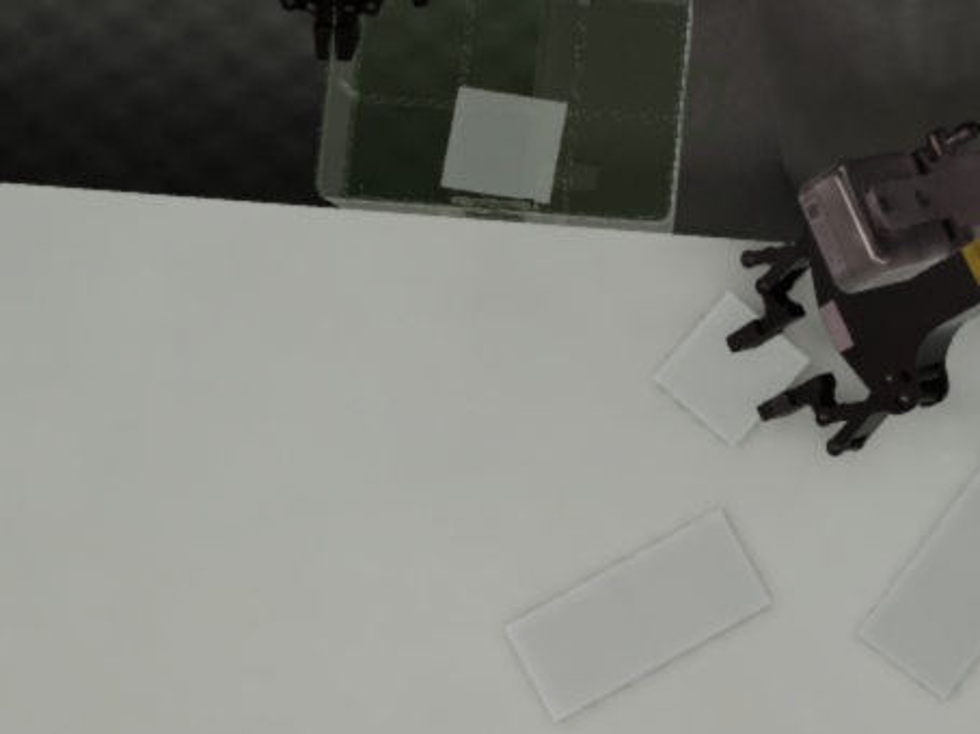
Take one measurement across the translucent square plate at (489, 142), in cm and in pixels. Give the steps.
True span ≈ 5.2 cm
Opposite edges: (449, 135), (559, 154)
Span in the image = sqrt((559 - 449)^2 + (154 - 135)^2) = 112 px
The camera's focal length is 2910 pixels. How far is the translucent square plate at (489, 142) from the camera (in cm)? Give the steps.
Depth = focal length * true span / span in the image = 2910 * 5.2 / 112 = 135.1 cm
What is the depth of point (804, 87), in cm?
140.3
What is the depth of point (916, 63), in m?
1.28
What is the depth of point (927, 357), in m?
1.17
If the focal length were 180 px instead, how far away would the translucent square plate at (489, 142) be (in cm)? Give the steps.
Depth = focal length * true span / span in the image = 180 * 5.2 / 112 = 8.4 cm
